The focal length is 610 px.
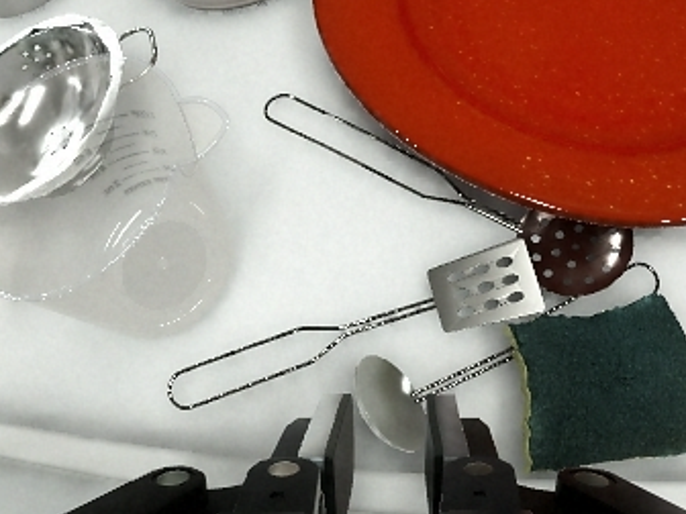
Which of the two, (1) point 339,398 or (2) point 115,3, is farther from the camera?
(2) point 115,3

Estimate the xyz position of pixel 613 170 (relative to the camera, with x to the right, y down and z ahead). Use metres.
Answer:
(0.105, -0.037, 0.221)

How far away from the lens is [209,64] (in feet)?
0.930

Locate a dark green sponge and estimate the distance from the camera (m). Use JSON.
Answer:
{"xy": [613, 406], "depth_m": 0.189}

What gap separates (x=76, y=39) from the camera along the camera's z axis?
0.861 feet

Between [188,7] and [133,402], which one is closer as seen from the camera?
[133,402]

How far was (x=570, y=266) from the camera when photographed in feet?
0.741

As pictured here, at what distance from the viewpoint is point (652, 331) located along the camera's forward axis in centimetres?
19.6

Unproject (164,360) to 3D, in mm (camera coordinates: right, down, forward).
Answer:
(-71, 39, 232)

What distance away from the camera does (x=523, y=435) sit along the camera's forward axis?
201 millimetres

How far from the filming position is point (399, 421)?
0.206 metres

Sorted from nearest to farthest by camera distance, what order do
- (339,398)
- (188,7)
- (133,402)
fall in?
(339,398) → (133,402) → (188,7)

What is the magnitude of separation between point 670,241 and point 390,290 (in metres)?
0.118

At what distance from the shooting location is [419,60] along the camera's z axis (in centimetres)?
25.4

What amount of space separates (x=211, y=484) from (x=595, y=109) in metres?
0.217

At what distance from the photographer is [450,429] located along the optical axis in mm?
114

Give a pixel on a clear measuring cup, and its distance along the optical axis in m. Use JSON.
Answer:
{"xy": [139, 207], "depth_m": 0.253}

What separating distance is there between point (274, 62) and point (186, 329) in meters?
0.131

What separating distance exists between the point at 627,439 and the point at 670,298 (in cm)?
6.5
